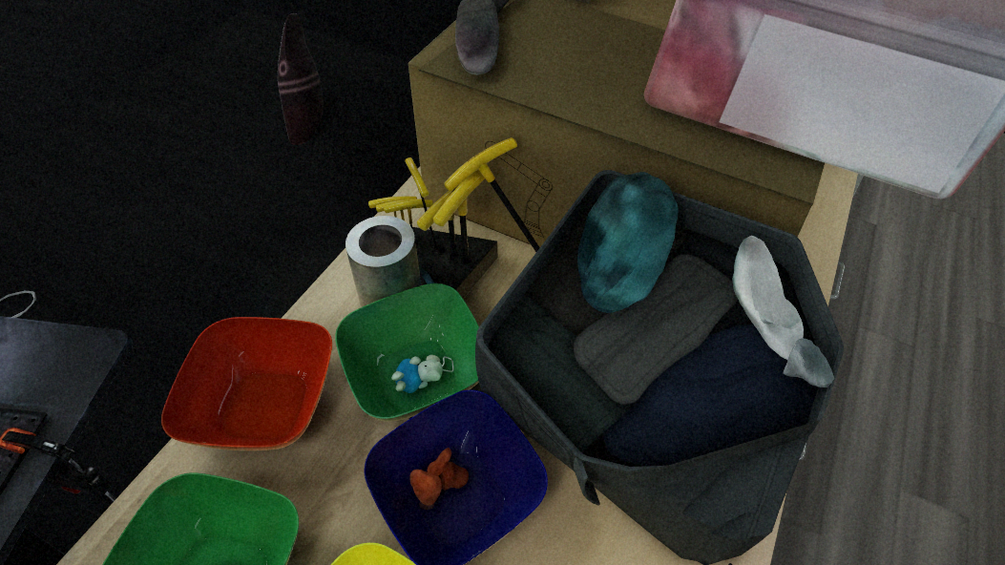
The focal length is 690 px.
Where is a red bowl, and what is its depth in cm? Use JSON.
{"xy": [223, 383], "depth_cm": 101.6}
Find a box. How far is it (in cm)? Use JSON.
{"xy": [806, 34], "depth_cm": 84.8}
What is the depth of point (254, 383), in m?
1.033
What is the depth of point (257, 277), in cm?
224.5
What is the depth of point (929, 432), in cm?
201.6
